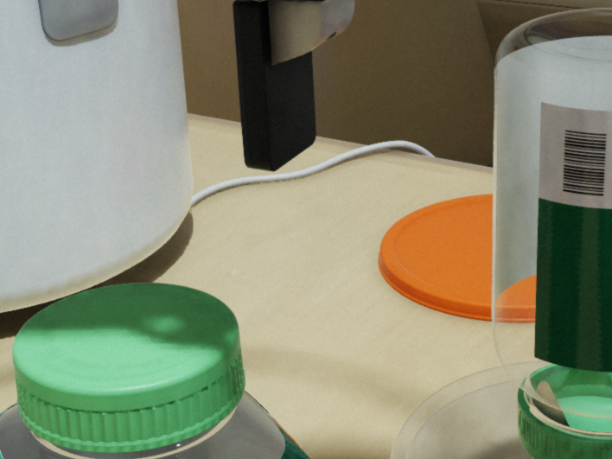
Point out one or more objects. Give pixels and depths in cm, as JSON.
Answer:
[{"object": "white cord", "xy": [419, 149], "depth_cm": 99.1}]

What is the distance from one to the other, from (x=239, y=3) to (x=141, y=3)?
0.47 meters

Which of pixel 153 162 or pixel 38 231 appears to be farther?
pixel 153 162

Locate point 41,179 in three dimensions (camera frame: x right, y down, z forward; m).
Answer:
(-0.139, -0.026, 0.719)

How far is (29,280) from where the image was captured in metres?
0.74

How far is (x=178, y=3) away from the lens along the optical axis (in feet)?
4.06

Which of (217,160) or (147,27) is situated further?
(217,160)

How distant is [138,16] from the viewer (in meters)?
0.74

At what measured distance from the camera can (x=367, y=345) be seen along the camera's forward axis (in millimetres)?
730

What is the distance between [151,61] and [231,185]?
0.19 m

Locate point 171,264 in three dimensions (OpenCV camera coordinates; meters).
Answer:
(-0.082, 0.022, 0.832)

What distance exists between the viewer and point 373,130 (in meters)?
1.45

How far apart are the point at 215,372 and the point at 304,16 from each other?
9.9 centimetres

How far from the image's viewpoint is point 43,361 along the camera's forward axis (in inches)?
13.24

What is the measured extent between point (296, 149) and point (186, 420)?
2.98 inches

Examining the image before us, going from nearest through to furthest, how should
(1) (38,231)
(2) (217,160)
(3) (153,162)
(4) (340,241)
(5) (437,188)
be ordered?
(1) (38,231) → (3) (153,162) → (4) (340,241) → (5) (437,188) → (2) (217,160)

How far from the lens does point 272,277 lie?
0.81 meters

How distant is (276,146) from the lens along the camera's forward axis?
0.965ft
